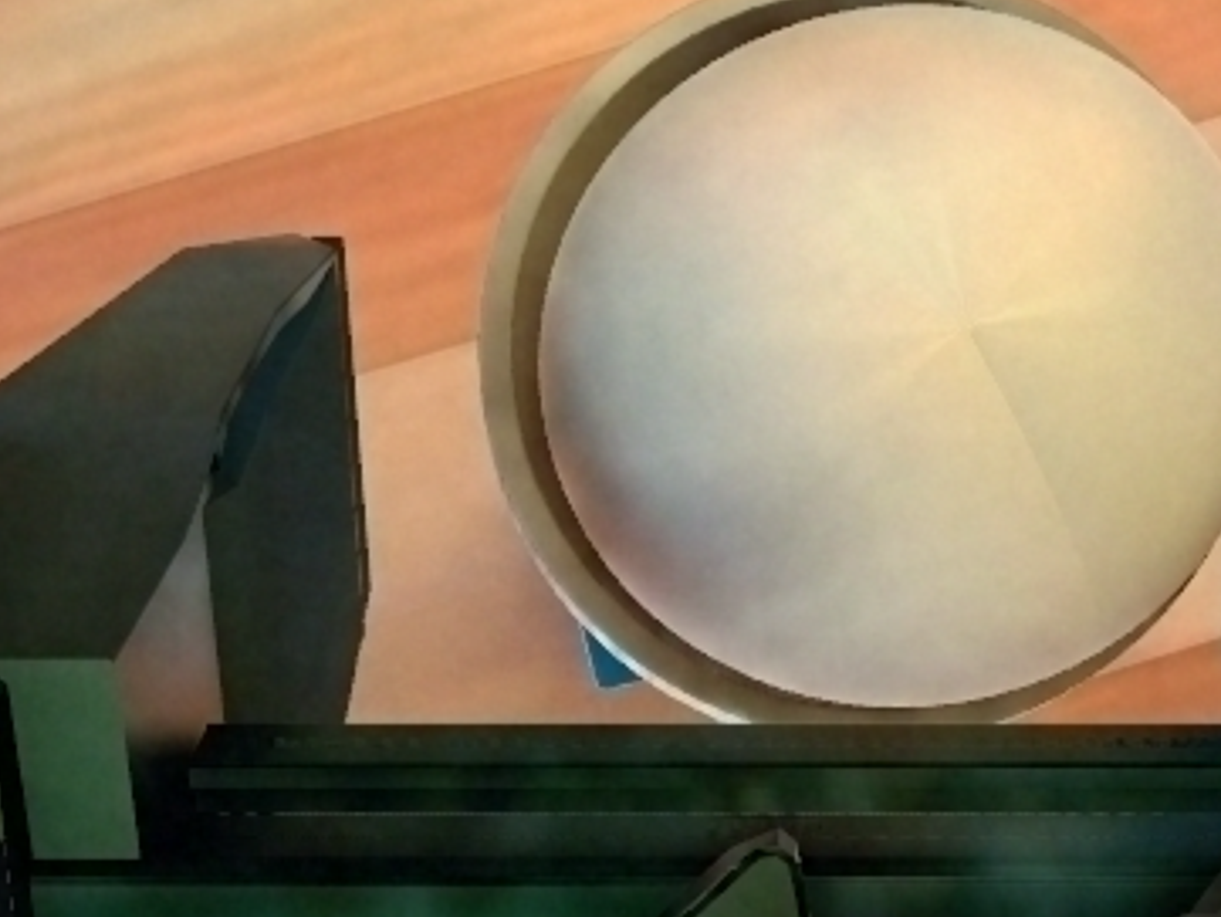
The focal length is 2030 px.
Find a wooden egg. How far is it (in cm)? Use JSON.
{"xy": [962, 448], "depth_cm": 9.6}
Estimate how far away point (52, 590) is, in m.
0.080
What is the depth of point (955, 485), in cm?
9.6
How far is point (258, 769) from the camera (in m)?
0.085
